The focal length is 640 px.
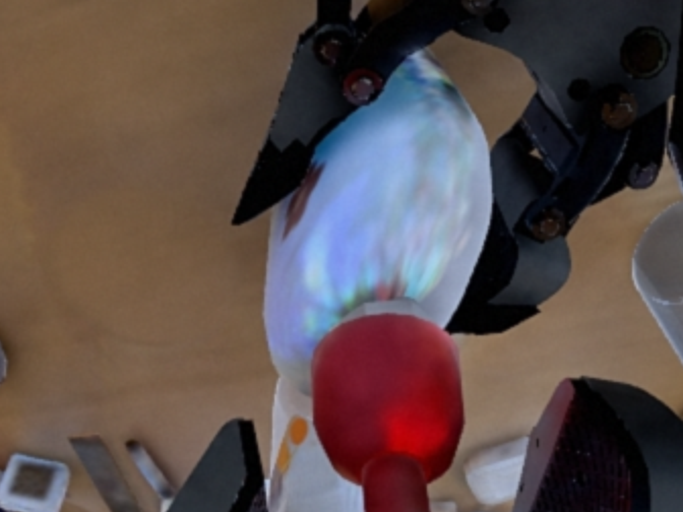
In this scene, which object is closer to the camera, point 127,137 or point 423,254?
point 423,254

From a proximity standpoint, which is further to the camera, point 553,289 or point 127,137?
point 127,137

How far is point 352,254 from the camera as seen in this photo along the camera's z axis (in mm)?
125

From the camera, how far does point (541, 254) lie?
15.6 cm

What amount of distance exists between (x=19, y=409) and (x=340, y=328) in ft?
1.03

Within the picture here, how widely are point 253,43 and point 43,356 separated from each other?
0.685 feet

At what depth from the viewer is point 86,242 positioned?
0.28 metres

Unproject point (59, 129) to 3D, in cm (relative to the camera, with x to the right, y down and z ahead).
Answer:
(-11.9, -5.4, 25.0)

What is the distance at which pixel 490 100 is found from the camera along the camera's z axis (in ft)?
0.81

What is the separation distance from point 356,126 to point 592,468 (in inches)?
3.91

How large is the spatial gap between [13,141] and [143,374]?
14.3cm

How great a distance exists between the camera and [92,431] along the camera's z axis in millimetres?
357

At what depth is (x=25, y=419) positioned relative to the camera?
1.158 ft

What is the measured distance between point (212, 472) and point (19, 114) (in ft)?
0.71

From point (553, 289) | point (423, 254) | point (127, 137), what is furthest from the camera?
point (127, 137)

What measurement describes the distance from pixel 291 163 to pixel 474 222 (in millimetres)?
53

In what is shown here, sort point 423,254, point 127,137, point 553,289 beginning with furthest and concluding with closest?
1. point 127,137
2. point 553,289
3. point 423,254

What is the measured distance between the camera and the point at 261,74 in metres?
0.24

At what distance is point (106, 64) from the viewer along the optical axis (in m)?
0.23

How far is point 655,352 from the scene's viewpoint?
0.33 m

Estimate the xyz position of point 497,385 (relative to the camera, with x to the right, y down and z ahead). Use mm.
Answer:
(85, 70, 336)

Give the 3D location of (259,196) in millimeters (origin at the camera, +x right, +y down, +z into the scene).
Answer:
(-21, -15, 162)

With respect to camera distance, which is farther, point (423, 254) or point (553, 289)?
point (553, 289)
